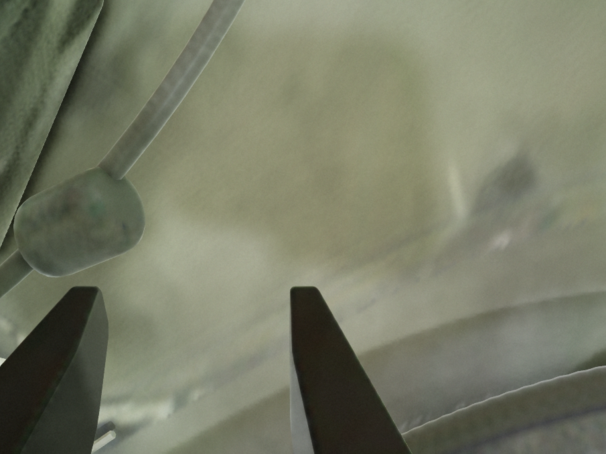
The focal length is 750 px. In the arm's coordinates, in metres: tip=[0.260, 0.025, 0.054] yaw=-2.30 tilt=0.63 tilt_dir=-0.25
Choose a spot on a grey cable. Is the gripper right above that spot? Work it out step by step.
Grey cable: pixel (49, 232)
Going straight down, the gripper lands at: (368, 199)
Offset right in the picture: about -0.048 m
Offset up in the picture: about 0.004 m
Picture right, in the arm's axes = (cos(yaw), sin(yaw)) = (cos(-2.30), sin(-2.30)) = (-0.666, -0.746)
Picture up, in the arm's axes = (-sin(yaw), cos(yaw)) = (0.746, -0.666)
Move = offset right * picture right + offset up * picture up = -0.048 * (-0.666, -0.746) + 0.004 * (0.746, -0.666) = (0.035, 0.033) m
Target = tip + move = (0.260, 0.025) + (0.035, 0.033) = (0.295, 0.058) m
Distance to move = sqrt(0.035^2 + 0.033^2) = 0.048 m
Lined up (within 0.02 m)? 0.048 >= 0.02, so no
